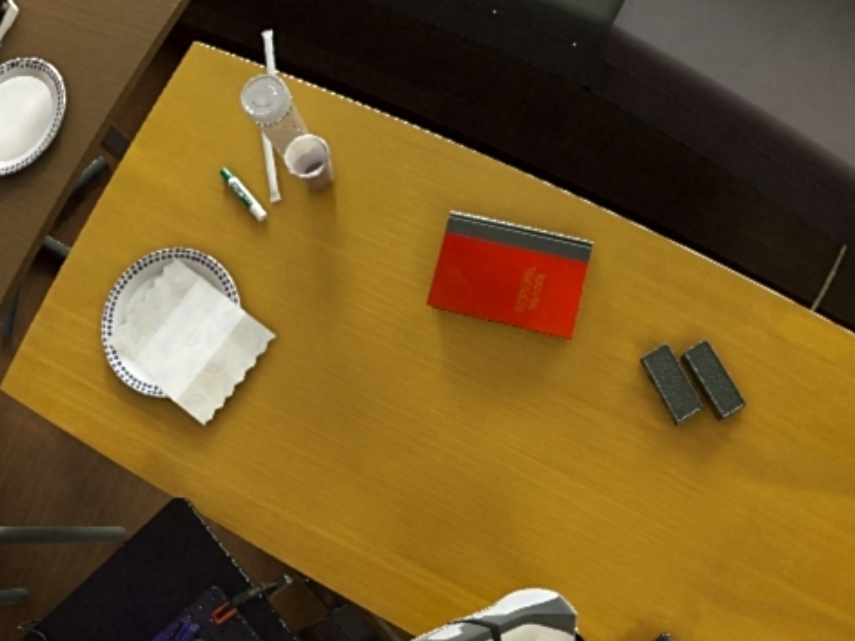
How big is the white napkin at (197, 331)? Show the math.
True size ≈ 19.2 cm
Endpoints: (156, 384), (225, 296)
Apparent size = sqrt((225 - 156)^2 + (384 - 296)^2) = 112 px
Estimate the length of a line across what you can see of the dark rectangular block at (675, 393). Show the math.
True size ≈ 11.9 cm
Endpoints: (652, 350), (689, 417)
Apparent size = sqrt((689 - 652)^2 + (417 - 350)^2) = 77 px
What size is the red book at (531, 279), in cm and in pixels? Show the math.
True size ≈ 23.4 cm
Endpoints: (438, 257), (582, 291)
Apparent size = sqrt((582 - 438)^2 + (291 - 257)^2) = 148 px
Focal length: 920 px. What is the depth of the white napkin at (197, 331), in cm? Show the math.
Depth = focal length * true size / apparent size = 920 * 19.2 / 112 = 157.7 cm
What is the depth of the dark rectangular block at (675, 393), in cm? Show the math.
Depth = focal length * true size / apparent size = 920 * 11.9 / 77 = 142.2 cm
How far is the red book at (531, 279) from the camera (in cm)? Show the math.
Depth = focal length * true size / apparent size = 920 * 23.4 / 148 = 145.5 cm
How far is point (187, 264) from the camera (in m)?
1.574
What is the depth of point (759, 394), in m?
1.374
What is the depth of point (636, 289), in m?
1.435
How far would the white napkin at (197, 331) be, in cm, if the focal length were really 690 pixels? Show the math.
Depth = focal length * true size / apparent size = 690 * 19.2 / 112 = 118.3 cm
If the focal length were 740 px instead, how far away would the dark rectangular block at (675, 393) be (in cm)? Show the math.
Depth = focal length * true size / apparent size = 740 * 11.9 / 77 = 114.4 cm
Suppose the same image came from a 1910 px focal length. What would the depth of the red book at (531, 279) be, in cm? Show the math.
Depth = focal length * true size / apparent size = 1910 * 23.4 / 148 = 302.0 cm
